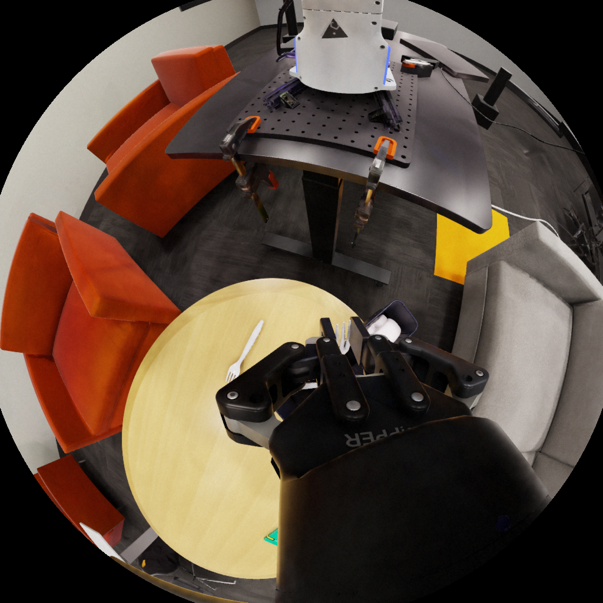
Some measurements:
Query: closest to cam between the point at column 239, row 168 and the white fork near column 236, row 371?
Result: The point at column 239, row 168
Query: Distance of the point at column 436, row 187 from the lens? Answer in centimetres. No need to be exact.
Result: About 24 centimetres
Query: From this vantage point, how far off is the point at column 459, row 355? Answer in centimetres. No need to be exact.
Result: About 69 centimetres
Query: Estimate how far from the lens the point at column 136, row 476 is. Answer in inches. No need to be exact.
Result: About 16 inches
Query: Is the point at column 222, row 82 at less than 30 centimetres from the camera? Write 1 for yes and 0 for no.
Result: 0
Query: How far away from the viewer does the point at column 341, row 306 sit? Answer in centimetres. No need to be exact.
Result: About 44 centimetres
